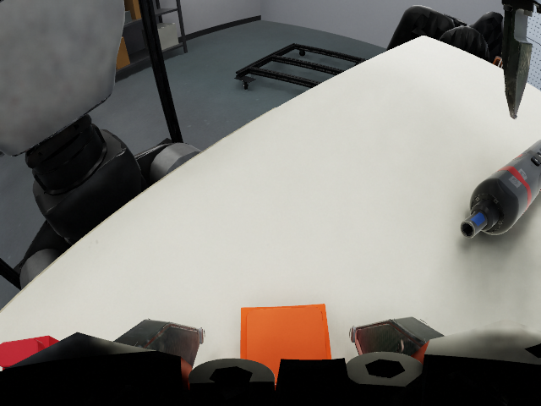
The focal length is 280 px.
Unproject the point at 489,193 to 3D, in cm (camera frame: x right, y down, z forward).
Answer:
(12.4, -0.6, 12.3)

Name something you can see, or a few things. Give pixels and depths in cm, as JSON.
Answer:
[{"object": "electric screwdriver", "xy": [495, 194], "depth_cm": 11.9}]

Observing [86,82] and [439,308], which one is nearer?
[439,308]

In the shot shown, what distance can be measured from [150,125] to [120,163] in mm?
1566

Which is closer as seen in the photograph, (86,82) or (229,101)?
(86,82)

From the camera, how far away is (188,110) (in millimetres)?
1736

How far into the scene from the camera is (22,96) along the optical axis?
144 mm

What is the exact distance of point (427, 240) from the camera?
5.38 inches

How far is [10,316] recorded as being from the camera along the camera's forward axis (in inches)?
4.00

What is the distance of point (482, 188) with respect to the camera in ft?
0.423

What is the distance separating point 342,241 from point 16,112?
260 millimetres

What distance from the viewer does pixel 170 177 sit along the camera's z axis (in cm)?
17.3

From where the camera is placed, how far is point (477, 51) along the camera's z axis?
1.221 meters

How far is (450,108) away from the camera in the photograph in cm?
24.0

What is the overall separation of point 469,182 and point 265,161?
15.1 centimetres

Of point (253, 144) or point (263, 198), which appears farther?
point (253, 144)

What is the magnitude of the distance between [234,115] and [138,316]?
5.485 feet

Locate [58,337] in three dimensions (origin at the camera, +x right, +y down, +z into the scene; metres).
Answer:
(-0.107, 0.068, 0.100)
